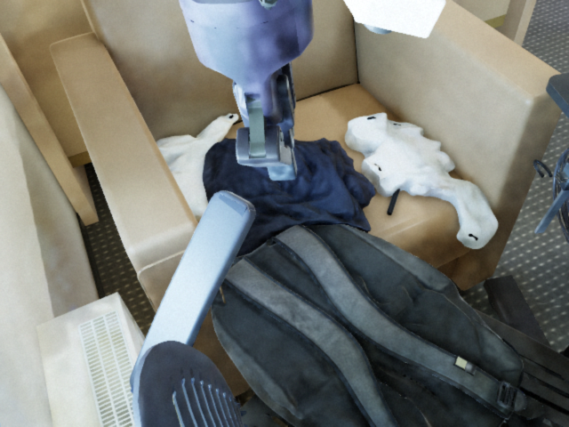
The white cloth at (x=414, y=161) vs the surface at (x=93, y=125): is the first one nearer the camera? Answer in JSON.

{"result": false}

The surface at (x=510, y=181) vs the surface at (x=560, y=52): is the first one nearer the camera? Answer in JSON.

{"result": true}

The surface at (x=135, y=184) vs the surface at (x=411, y=134): is the first one nearer the camera? Answer in JSON.

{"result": true}

